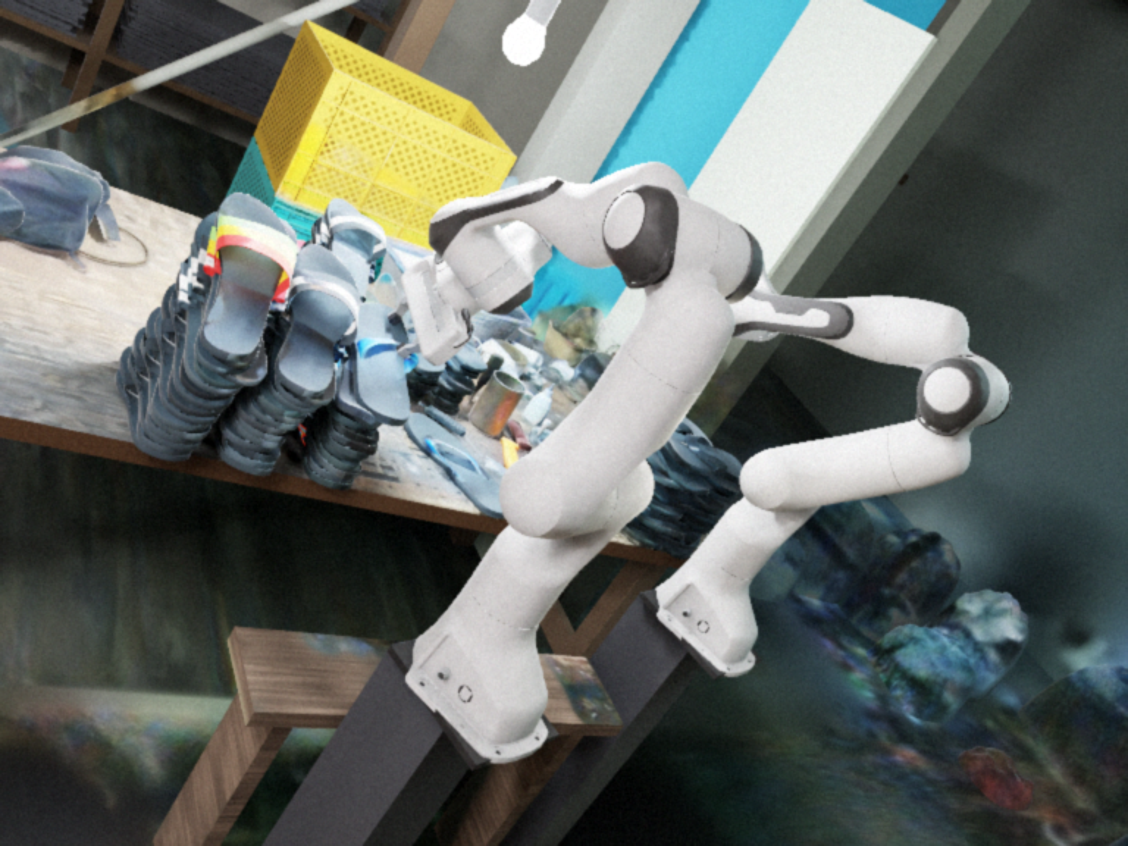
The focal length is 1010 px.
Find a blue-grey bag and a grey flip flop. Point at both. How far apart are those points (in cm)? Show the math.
Blue-grey bag: at (59, 210), depth ≈ 170.0 cm
Grey flip flop: at (369, 347), depth ≈ 156.7 cm
Difference in the image plane ≈ 59.8 cm
Depth difference = 170.0 - 156.7 = 13.3 cm
Total distance = √(difference in the image plane² + depth difference²) = √(59.8² + 13.3²) = 61.3 cm
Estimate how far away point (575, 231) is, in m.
1.31
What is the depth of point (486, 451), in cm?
200.1
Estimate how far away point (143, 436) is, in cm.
139.8
